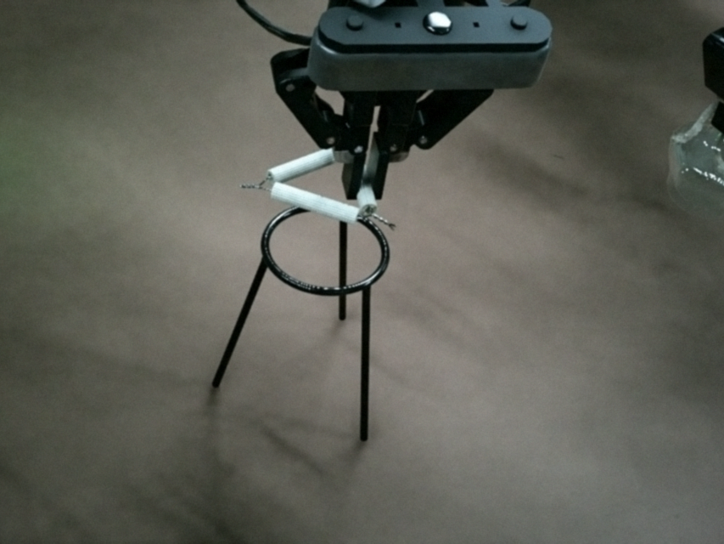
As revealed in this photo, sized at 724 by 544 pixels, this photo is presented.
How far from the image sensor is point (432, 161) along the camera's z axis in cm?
116.9

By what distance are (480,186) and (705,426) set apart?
0.28 meters

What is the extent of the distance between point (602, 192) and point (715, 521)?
0.33 metres

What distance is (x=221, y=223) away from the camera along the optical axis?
1080 millimetres

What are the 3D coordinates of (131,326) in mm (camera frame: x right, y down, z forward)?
(-162, 39, 992)

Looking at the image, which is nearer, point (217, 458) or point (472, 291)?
point (217, 458)

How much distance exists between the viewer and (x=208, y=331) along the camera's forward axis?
999 millimetres

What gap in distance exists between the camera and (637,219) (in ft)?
3.78

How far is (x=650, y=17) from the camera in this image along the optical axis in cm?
137.1

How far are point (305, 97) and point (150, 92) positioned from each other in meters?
0.41

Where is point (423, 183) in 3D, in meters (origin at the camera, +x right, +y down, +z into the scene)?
(0.050, -0.072, 1.147)

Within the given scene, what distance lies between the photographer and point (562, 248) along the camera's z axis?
111.5 centimetres

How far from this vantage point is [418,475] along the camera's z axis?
0.94 meters

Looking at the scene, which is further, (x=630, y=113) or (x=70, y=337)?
(x=630, y=113)

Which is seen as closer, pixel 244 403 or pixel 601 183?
pixel 244 403

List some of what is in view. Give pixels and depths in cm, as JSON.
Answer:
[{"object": "black tripod", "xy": [265, 241], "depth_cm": 88.8}, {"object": "white clay triangle", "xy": [339, 211], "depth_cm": 84.9}, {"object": "clear container", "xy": [699, 175], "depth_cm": 108.9}]

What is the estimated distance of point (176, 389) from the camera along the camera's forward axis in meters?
0.96

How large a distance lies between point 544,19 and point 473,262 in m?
0.40
